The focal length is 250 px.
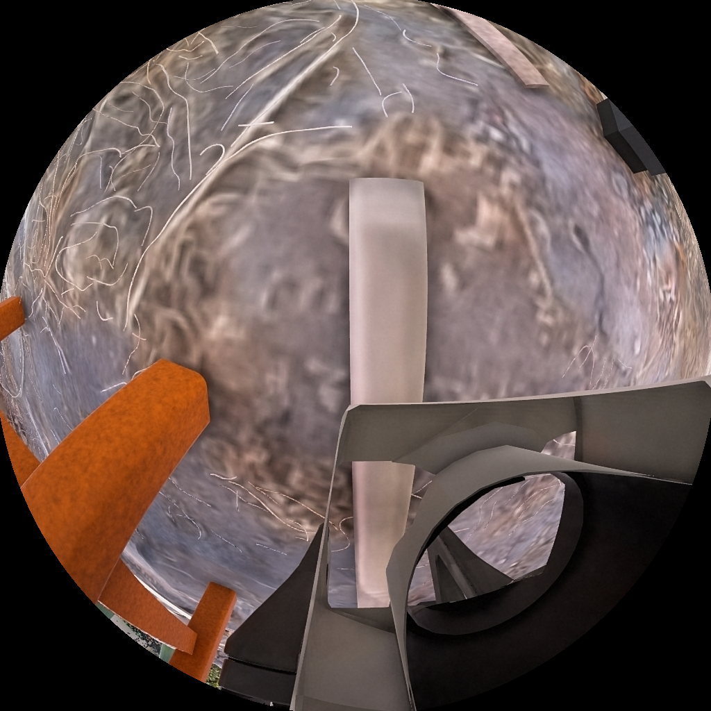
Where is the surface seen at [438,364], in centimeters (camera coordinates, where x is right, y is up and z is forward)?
(3.5, -0.4, 10.1)

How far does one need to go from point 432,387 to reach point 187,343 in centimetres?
11.2

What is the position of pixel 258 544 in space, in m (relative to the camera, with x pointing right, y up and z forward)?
(-0.068, -0.133, 0.130)

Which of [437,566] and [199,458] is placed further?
[199,458]

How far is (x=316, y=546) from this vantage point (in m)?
0.077

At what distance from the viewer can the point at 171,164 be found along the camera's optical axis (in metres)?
0.079

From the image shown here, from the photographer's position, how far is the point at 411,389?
95mm

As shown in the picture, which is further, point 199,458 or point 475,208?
point 199,458

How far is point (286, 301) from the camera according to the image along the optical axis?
0.095 metres

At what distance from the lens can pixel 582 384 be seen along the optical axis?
10.1 centimetres

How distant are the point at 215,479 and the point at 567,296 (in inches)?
8.63

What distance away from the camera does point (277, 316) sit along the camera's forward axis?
9.6cm

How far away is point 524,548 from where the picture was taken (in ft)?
0.434

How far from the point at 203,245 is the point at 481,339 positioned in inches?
5.09

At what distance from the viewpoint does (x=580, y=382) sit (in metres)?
0.101

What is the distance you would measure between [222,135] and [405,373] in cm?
14.3

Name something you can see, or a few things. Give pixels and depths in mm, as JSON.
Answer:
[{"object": "orange stool", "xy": [113, 473], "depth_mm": 42}]
